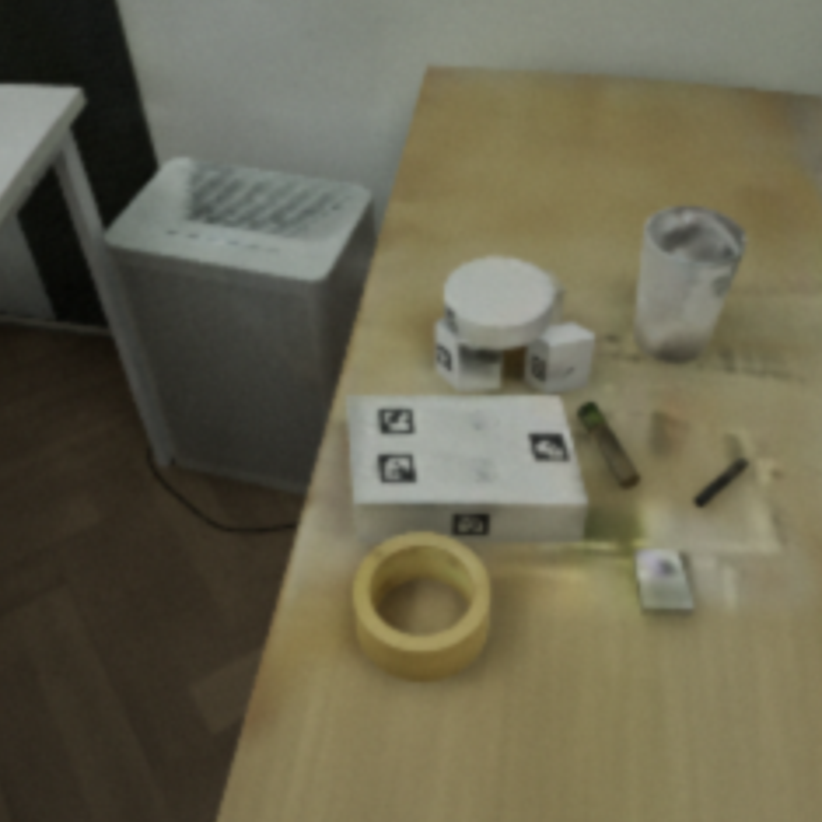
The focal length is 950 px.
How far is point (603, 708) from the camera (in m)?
0.671
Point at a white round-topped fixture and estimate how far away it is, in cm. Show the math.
Pixel: (477, 337)
Edge pixels: (437, 321), (580, 327)
Apparent size = √((580 − 437)² + (327 − 321)²) = 143 px
Physical size ≈ 13.1 cm
Distance from the camera = focal length × physical size ÷ apparent size = 950 × 13.1 ÷ 143 = 87.0 cm
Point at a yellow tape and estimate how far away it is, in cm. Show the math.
Pixel: (428, 554)
Edge pixels: (421, 532), (421, 681)
Apparent size = 681 − 532 = 149 px
Physical size ≈ 10.8 cm
Distance from the camera = focal length × physical size ÷ apparent size = 950 × 10.8 ÷ 149 = 68.9 cm
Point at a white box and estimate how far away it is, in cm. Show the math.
Pixel: (536, 498)
Edge pixels: (350, 468), (580, 468)
Apparent size = 580 − 350 = 230 px
Physical size ≈ 18.5 cm
Distance from the camera = focal length × physical size ÷ apparent size = 950 × 18.5 ÷ 230 = 76.4 cm
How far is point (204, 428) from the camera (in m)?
1.591
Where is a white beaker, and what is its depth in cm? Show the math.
Pixel: (708, 253)
Edge pixels: (680, 363), (697, 207)
Apparent size = √((697 − 680)² + (363 − 207)²) = 157 px
Physical size ≈ 14.8 cm
Distance from the camera = focal length × physical size ÷ apparent size = 950 × 14.8 ÷ 157 = 89.6 cm
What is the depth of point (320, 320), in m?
1.336
